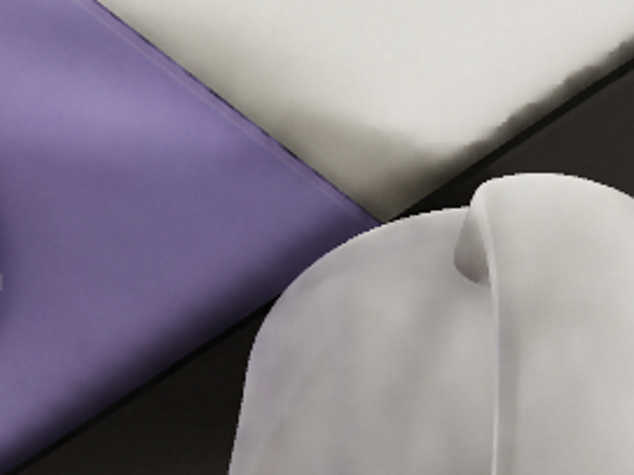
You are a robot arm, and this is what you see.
**Can you tell if pixel 36,71 is more than 180 mm away from the camera?**
Yes.

**How much distance separates the camera from pixel 246,295? Tell me briefly.**
Roughly 348 mm.

**Need depth of pixel 136,272 from the camera. Tell me briefly.**
Roughly 344 mm.

**Pixel 616,279 or pixel 270,347, which one's closer? Tell me briefly.**
Pixel 616,279, by the look of it.

**Where along the depth axis is pixel 611,300, counting from the camera? Answer in a sentence.**
It's roughly 140 mm from the lens.

**Depth estimate for pixel 548,422, please. Answer in a sentence.**
It's roughly 127 mm from the lens.

**What is the direct line distance between pixel 270,347 and pixel 611,300? Tell me briefly.**
Looks like 128 mm.

**I need the actual distance from pixel 246,295 to pixel 136,272, not the on-screen one. Answer in a sentence.**
My estimate is 35 mm.

